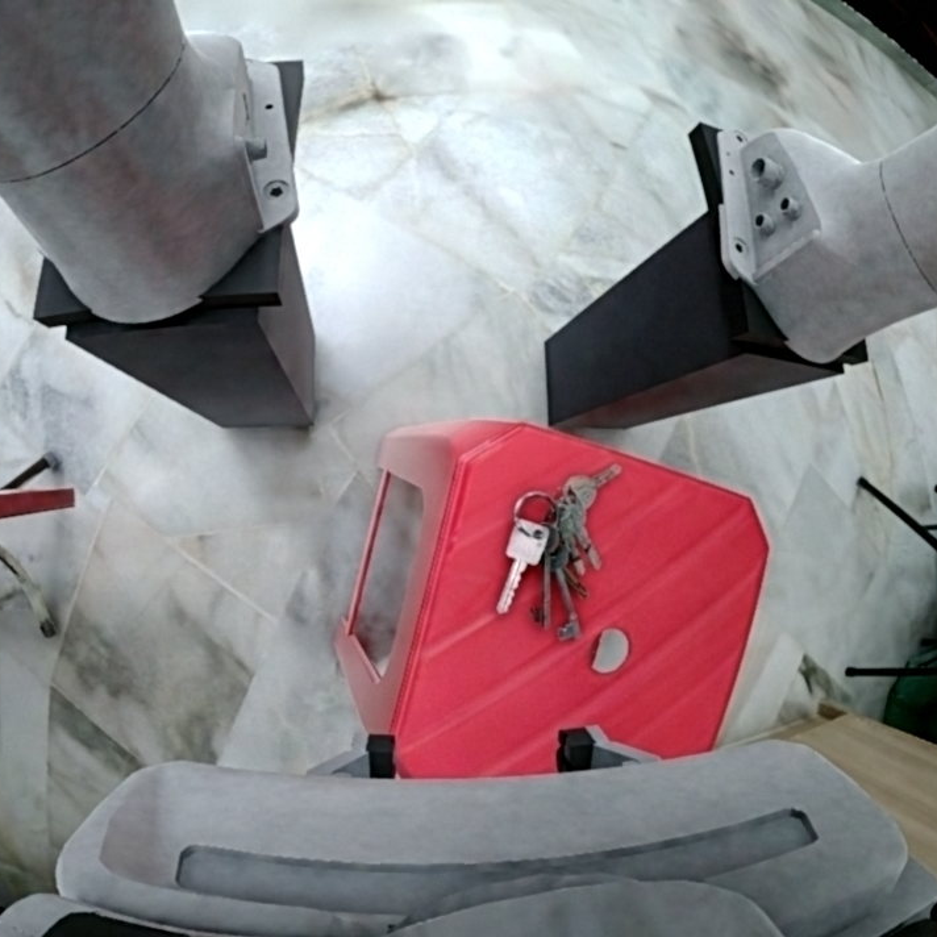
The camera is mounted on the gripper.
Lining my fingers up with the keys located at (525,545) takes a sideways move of 4.4 centimetres right.
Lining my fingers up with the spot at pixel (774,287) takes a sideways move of 24.3 centimetres right.
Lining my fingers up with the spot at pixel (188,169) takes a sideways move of 12.8 centimetres left.
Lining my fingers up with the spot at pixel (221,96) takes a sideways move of 12.1 centimetres left.
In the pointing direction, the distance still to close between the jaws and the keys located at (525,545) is 14.1 centimetres.
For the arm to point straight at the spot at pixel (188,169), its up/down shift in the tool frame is 24.4 centimetres up.
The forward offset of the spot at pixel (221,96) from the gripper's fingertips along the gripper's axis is 1.9 centimetres.
